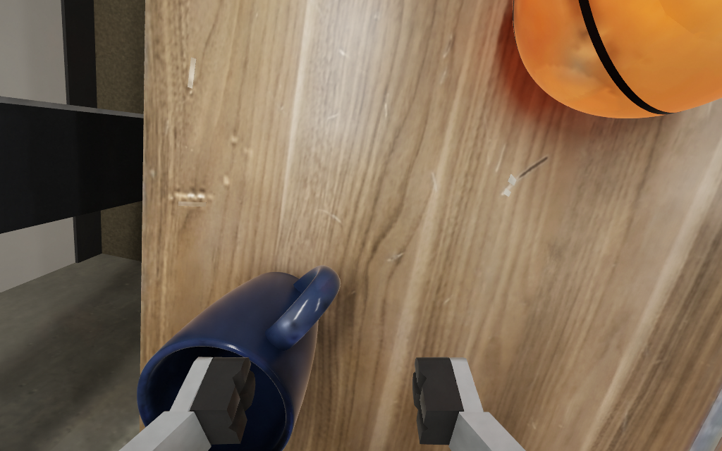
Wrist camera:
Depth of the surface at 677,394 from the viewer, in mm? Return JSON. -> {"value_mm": 259}
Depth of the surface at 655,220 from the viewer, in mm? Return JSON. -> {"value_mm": 228}
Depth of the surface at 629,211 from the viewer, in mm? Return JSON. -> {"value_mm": 228}
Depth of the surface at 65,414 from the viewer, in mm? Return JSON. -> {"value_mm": 624}
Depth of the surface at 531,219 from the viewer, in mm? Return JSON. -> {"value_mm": 234}
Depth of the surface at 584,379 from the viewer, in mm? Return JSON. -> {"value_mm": 261}
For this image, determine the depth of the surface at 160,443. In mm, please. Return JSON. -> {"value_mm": 75}
